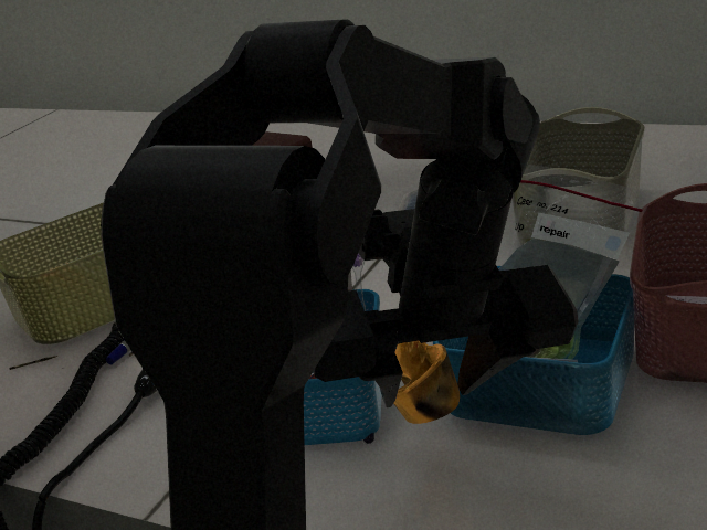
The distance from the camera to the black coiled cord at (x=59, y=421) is 86cm.
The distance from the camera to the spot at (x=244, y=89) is 38cm.
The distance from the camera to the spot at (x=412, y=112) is 44cm.
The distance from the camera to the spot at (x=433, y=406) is 70cm.
